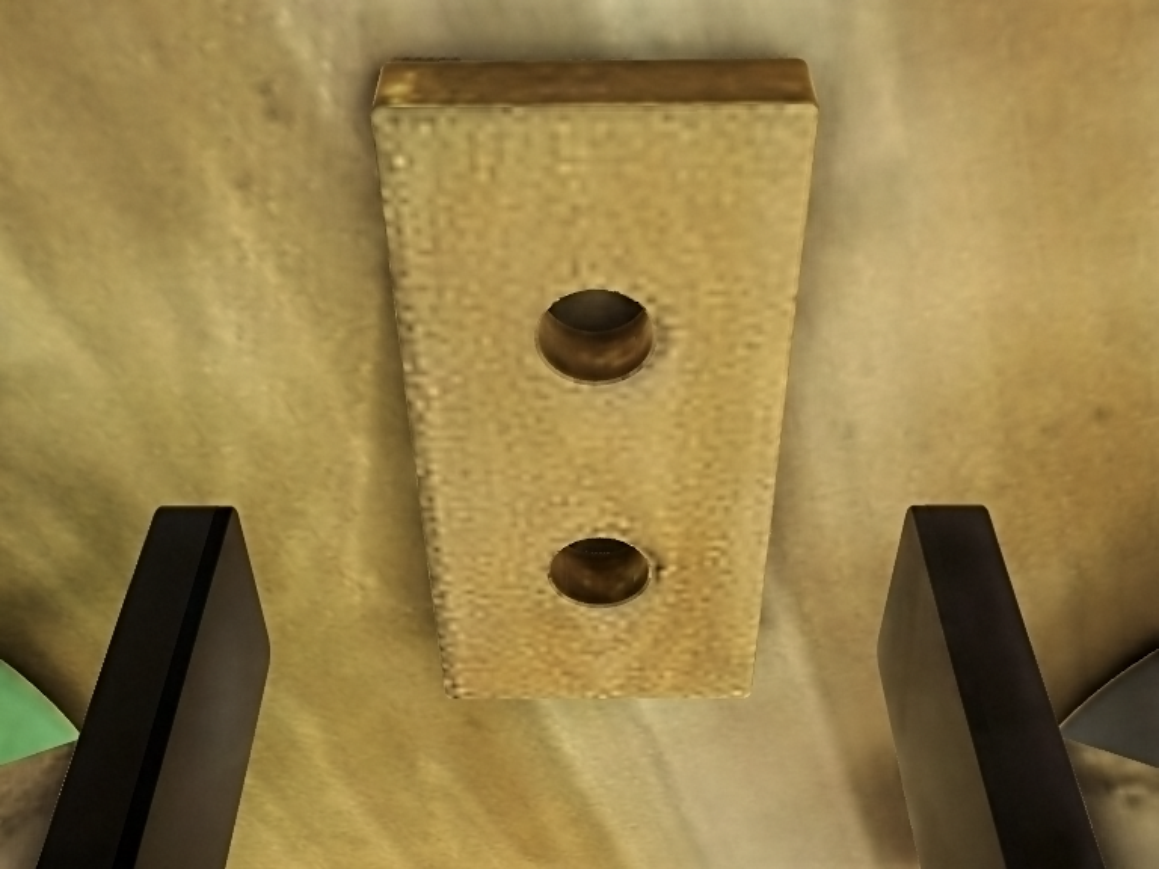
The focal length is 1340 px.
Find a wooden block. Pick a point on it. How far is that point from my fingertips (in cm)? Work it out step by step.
Where the fingertips would meet: at (572, 538), depth ≈ 12.9 cm
Wooden block: at (731, 204), depth ≈ 12.9 cm
Ahead = object depth - fingertip depth = 12.9 - 12.9 = 0.0 cm
Right of the fingertips ≈ 1.5 cm
Down from the fingertips ≈ -3.2 cm
Straight-line distance = √(ahead² + right² + down²) = √(0.0² + 1.5² + (-3.2)²) = 3.5 cm
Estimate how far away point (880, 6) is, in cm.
12.6
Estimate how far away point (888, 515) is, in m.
0.171
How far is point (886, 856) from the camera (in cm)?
22.6
